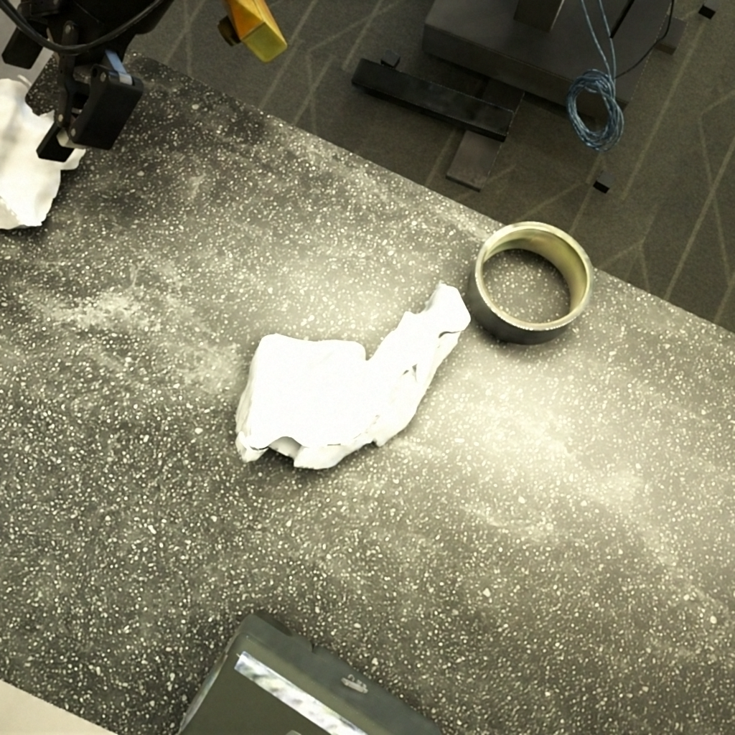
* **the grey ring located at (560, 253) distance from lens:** 57.1 centimeters
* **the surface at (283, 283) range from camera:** 58.9 centimeters
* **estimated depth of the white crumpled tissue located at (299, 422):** 51.8 centimeters
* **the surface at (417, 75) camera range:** 157.7 centimeters
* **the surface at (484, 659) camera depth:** 53.6 centimeters
